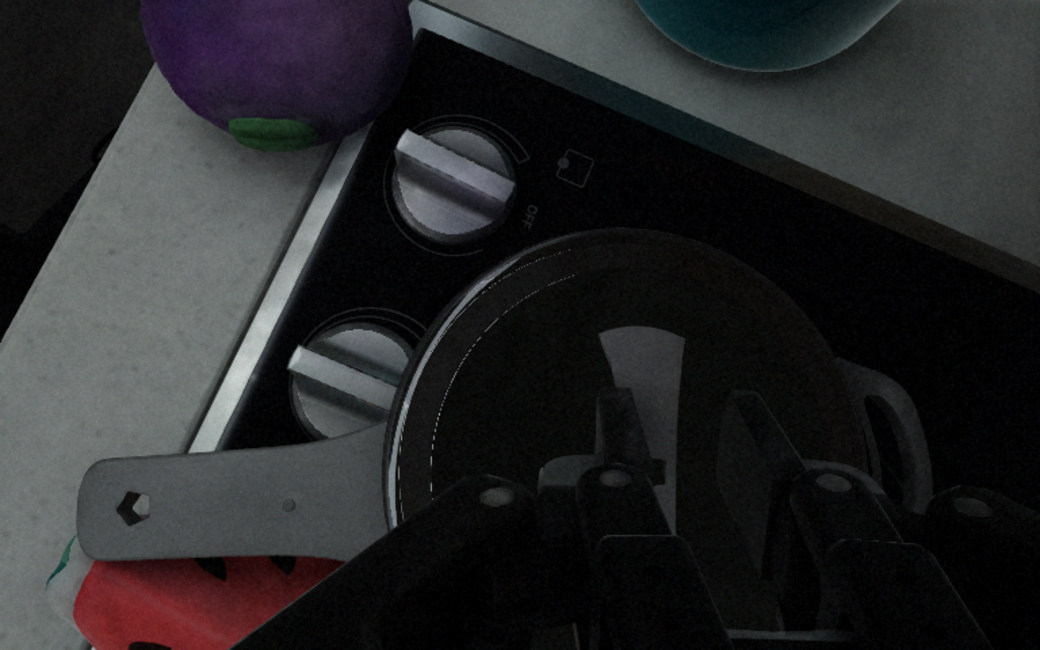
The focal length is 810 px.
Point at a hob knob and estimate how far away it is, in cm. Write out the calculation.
Location: (439, 199)
Edge pixels: (454, 126), (454, 245)
Size in pixels = 245 - 126 = 119 px
Actual size ≈ 4.1 cm
Depth = focal length * actual size / size in pixels = 810 * 4.1 / 119 = 27.9 cm
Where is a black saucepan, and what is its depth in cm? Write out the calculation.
Location: (268, 496)
Edge pixels: (228, 449), (242, 556)
Size in pixels = sqrt((242 - 228)^2 + (556 - 449)^2) = 108 px
Actual size ≈ 2.5 cm
Depth = focal length * actual size / size in pixels = 810 * 2.5 / 108 = 18.8 cm
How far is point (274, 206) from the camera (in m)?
0.276
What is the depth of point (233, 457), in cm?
18.7
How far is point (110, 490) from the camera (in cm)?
18.3
